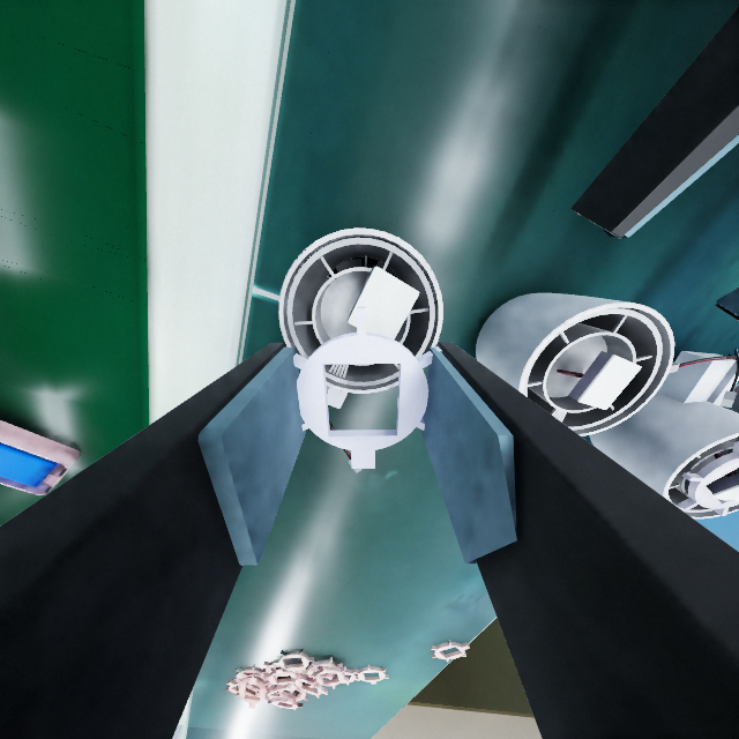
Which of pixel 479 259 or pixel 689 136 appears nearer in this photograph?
pixel 689 136

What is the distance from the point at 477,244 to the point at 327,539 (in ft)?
0.85

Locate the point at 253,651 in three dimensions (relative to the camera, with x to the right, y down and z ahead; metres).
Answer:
(-0.146, 0.356, 0.309)

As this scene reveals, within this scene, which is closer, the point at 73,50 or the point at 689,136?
the point at 689,136

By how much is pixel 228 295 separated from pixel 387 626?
0.39m

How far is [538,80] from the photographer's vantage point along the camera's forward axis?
0.10 metres

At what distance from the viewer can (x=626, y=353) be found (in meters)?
0.10

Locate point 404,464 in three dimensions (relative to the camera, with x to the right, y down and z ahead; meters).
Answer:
(0.027, 0.074, 0.190)

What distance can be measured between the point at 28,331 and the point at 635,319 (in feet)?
1.06

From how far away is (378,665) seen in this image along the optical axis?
0.33 meters

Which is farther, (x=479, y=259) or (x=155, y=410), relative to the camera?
(x=155, y=410)

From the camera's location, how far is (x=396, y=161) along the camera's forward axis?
0.12 m

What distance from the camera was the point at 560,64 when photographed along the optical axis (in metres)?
0.10

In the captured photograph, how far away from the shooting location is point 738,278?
13.8cm

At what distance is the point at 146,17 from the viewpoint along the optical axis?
0.318 feet

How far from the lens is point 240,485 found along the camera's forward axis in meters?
0.04

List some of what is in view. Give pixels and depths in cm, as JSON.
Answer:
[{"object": "ring", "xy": [311, 392], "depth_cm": 6.8}]

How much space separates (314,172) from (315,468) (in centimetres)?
18.7
